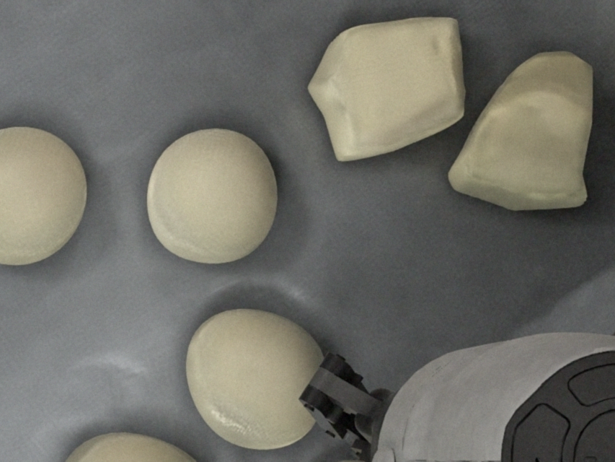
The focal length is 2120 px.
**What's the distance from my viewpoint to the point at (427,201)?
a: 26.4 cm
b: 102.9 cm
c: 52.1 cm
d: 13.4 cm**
b

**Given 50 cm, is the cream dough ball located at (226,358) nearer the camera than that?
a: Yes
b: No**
b

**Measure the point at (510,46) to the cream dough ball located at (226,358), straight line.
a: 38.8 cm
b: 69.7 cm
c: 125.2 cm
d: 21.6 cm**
d

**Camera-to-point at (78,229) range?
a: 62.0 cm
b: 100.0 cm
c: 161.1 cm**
b

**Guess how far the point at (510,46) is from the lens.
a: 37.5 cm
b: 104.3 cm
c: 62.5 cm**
b

